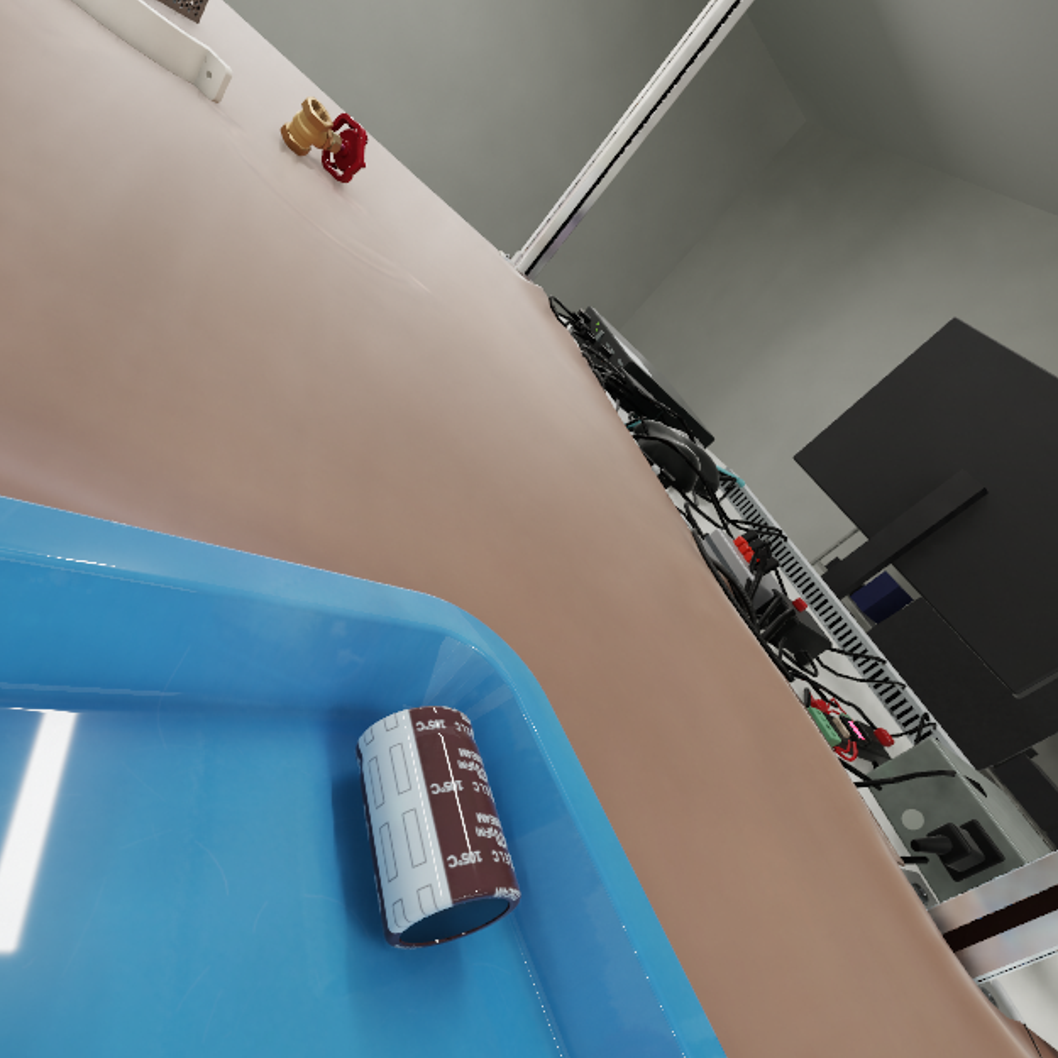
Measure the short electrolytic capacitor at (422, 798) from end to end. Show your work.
Actual size: about 5.2 cm
Opposite edges: (401, 711), (458, 939)
Size in pixels = sqrt((458 - 401)^2 + (939 - 711)^2) = 235 px
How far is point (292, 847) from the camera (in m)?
0.136
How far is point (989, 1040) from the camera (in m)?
0.311
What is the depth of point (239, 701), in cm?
14.9
